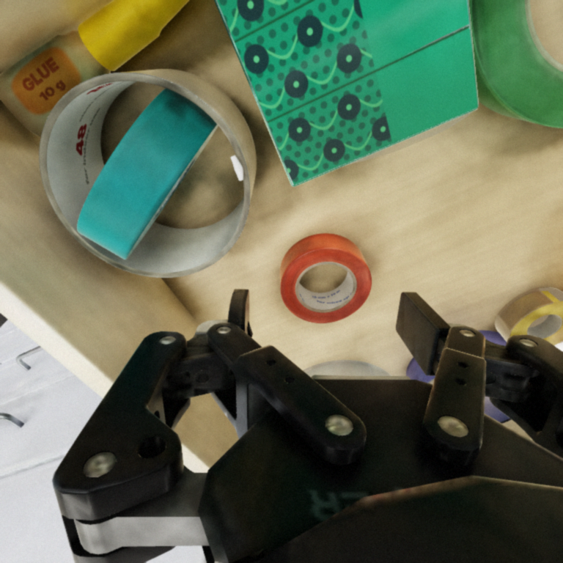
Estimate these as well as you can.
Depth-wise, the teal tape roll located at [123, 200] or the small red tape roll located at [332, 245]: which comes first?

teal tape roll

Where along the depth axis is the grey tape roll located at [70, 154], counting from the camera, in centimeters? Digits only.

14.4

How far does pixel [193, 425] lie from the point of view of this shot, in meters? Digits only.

0.190

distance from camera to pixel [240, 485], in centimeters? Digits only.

6.8

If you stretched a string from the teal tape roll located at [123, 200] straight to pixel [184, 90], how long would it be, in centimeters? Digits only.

4.3

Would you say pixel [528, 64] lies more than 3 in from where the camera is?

Yes

